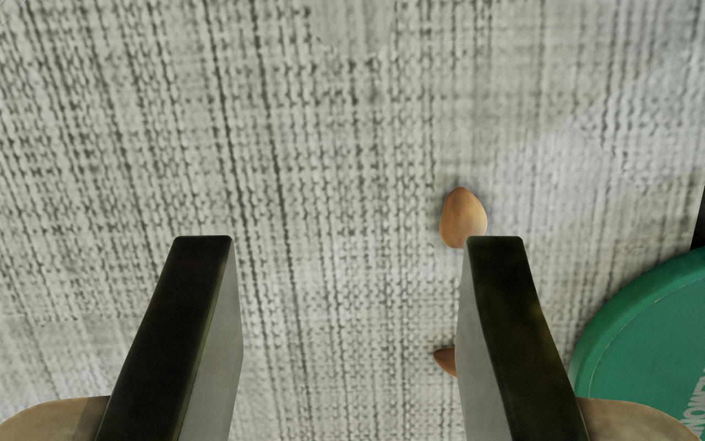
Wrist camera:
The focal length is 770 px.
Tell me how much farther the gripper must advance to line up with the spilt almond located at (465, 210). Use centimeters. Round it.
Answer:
8cm
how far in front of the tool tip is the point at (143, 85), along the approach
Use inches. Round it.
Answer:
3in
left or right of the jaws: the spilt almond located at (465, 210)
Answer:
right
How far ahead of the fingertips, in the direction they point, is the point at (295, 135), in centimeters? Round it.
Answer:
8cm
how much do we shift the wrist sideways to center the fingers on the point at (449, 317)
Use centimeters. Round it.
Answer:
3cm right
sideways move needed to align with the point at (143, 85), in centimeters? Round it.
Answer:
5cm left
